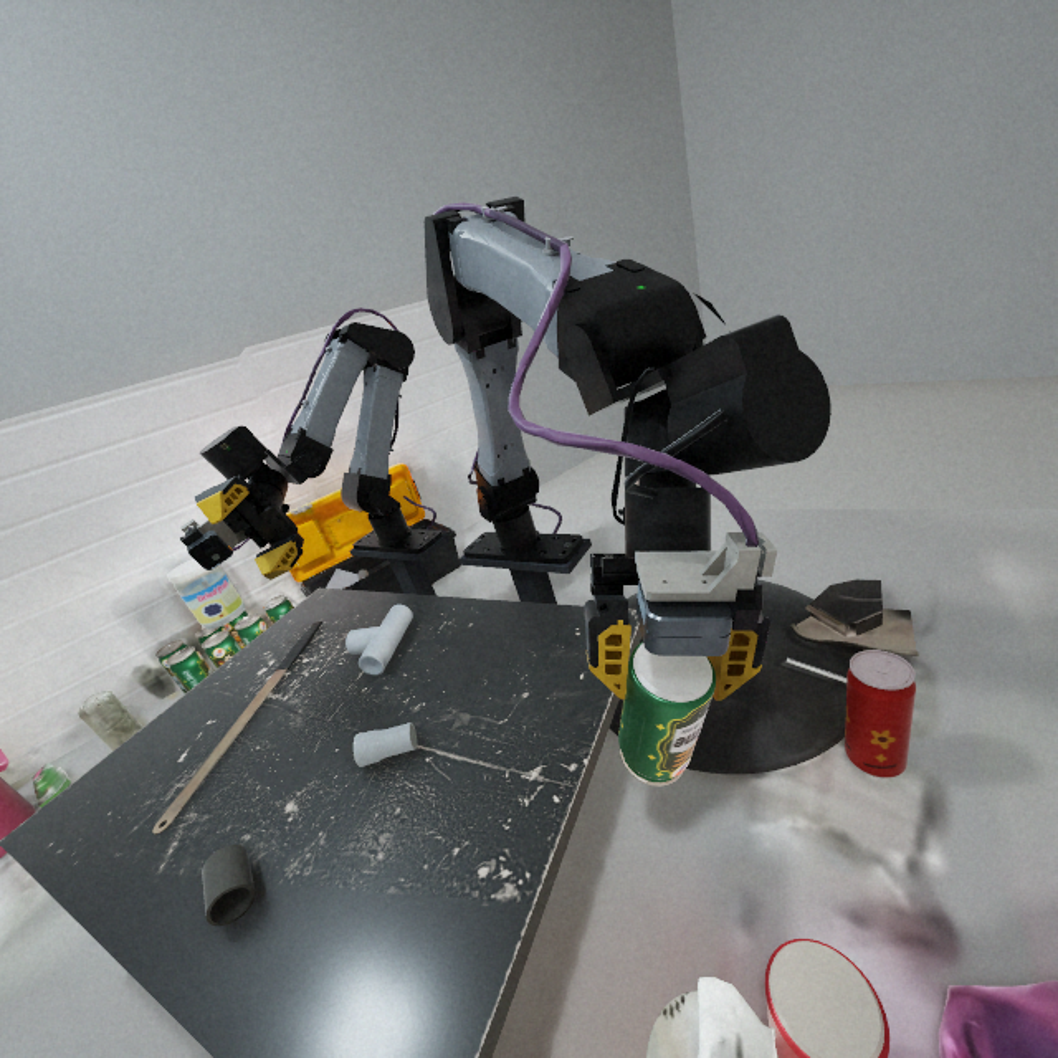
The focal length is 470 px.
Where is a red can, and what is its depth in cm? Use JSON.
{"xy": [888, 718], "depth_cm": 47.7}
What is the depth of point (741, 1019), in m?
0.294
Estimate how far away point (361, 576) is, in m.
1.160
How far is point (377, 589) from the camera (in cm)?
111.4
